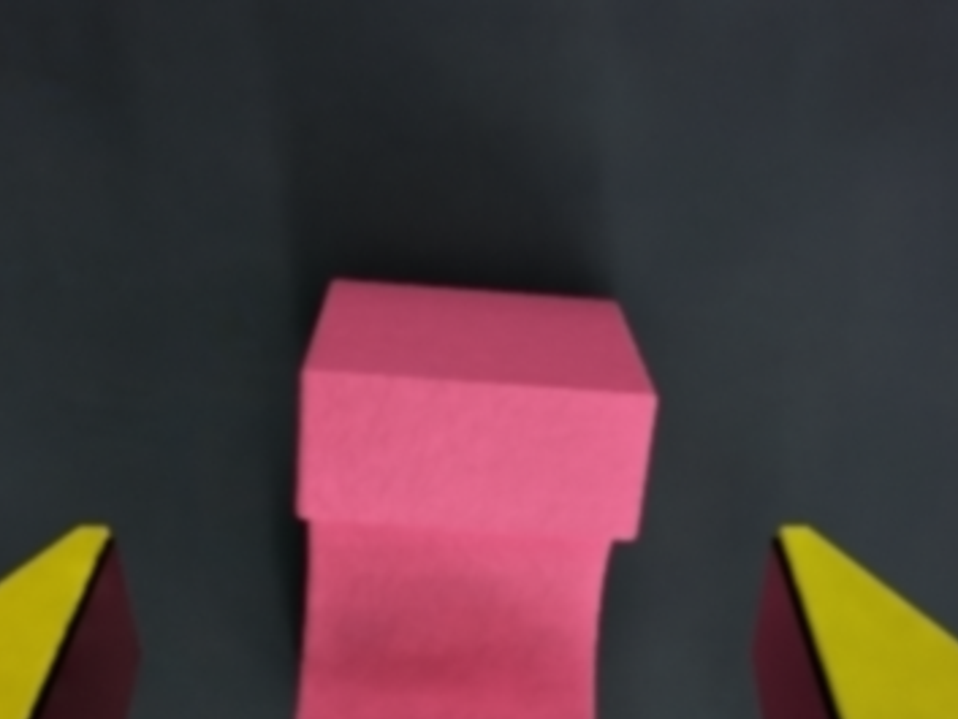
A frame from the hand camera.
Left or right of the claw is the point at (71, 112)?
left
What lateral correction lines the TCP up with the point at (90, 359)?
5.5 cm left
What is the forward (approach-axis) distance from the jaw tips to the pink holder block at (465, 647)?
3.1 cm
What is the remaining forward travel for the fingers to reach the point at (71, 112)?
6.8 cm
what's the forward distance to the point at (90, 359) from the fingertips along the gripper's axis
6.0 cm
